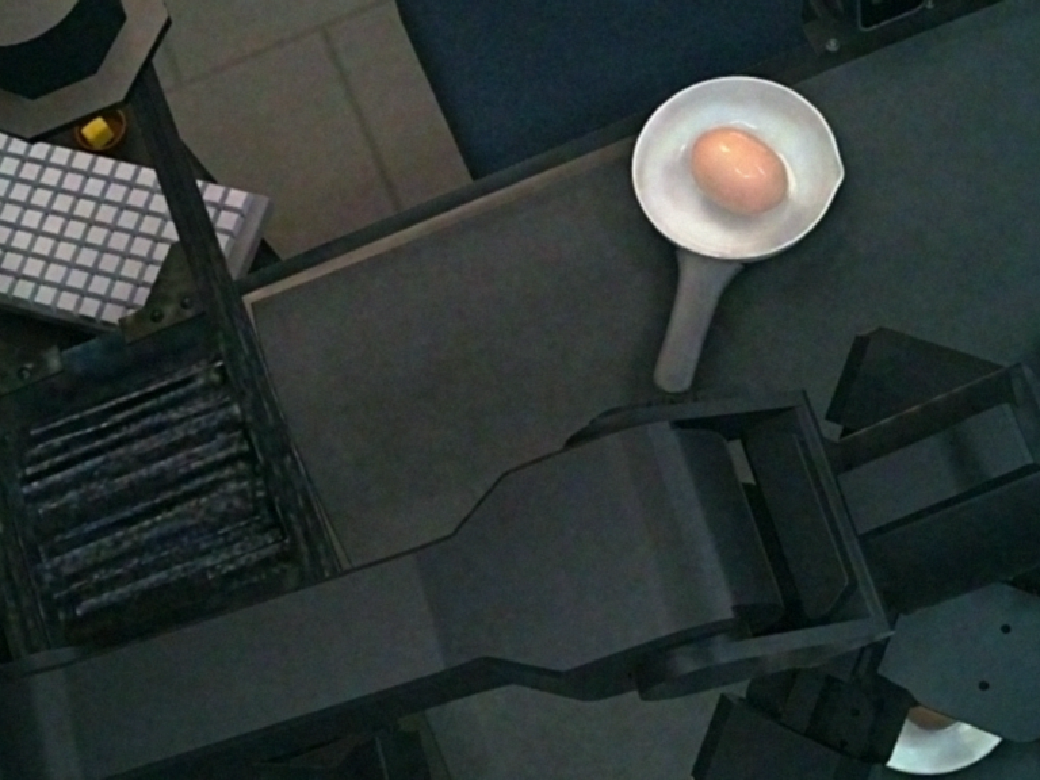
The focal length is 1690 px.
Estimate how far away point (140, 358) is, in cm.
101.7
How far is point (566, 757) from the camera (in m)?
0.898
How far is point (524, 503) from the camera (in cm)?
46.9
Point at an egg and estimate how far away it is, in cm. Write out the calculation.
Location: (737, 171)
Edge pixels: (692, 148), (785, 194)
Span in pixels = √((785 − 692)² + (194 − 148)²) = 104 px
Physical span ≈ 6.0 cm
Depth = focal length × physical span / span in pixels = 1690 × 6.0 / 104 = 97.5 cm
